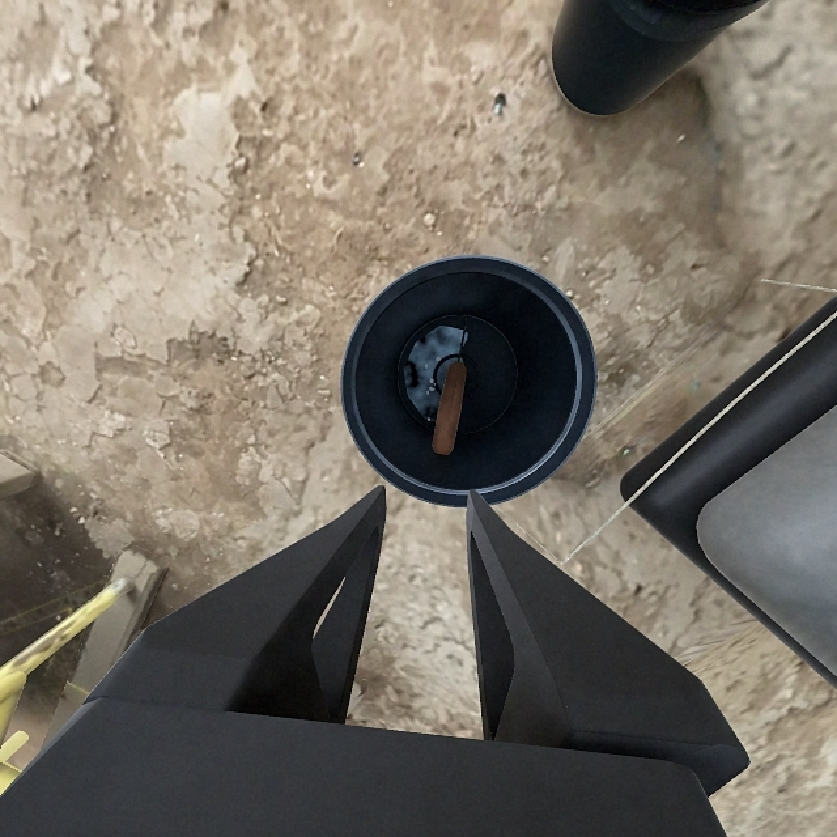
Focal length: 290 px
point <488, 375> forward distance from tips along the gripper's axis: 16 cm.
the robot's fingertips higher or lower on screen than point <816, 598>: Higher.
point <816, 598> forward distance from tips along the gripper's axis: 4 cm.
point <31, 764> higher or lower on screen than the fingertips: Lower.
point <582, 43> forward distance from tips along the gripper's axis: 25 cm.
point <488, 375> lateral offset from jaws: Right 5 cm.
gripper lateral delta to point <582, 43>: Right 11 cm.
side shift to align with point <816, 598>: Right 23 cm.
